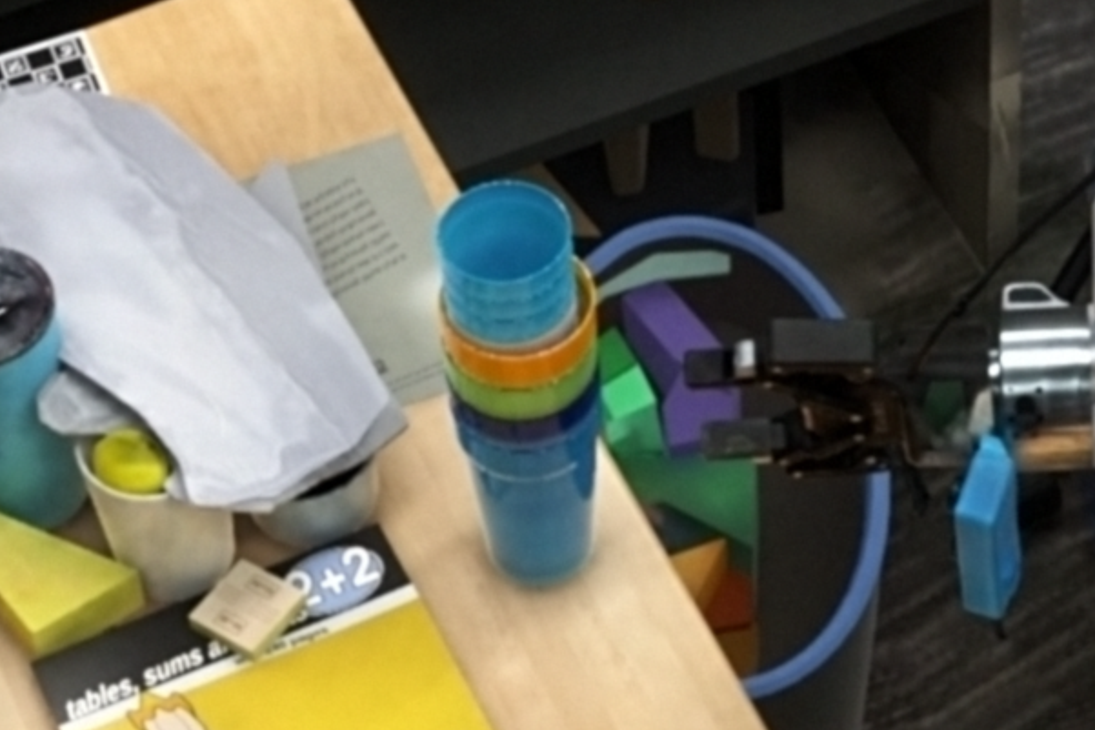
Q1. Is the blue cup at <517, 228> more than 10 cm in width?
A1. nope

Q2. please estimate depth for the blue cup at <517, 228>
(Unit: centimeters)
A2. 240 cm

